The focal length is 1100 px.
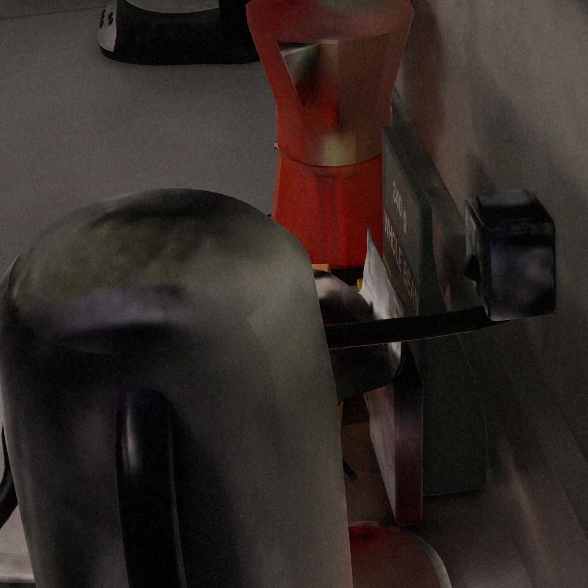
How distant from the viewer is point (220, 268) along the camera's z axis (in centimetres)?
39.0

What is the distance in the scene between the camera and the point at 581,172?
1.596 ft

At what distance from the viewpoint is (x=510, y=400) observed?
589 millimetres

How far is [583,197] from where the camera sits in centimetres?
48.8

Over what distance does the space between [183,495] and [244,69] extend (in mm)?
823

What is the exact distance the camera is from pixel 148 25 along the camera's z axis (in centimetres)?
115.4

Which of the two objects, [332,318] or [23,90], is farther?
[23,90]

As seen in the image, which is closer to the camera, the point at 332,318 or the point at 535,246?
the point at 535,246

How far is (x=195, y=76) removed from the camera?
1.145m

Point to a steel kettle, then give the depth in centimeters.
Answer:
(194, 349), 36.9 centimeters

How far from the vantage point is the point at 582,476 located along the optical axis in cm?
52.3

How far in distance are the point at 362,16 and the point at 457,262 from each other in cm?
16.2

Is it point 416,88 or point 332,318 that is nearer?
point 332,318

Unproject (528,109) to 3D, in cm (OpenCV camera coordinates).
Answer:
(11.6, -9.1, 54.7)

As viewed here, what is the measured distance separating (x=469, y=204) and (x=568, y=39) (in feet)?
0.327

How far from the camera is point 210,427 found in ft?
1.241

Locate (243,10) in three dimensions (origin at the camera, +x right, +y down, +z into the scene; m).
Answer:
(-0.052, -0.291, 1.131)

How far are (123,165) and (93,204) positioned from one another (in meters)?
0.571
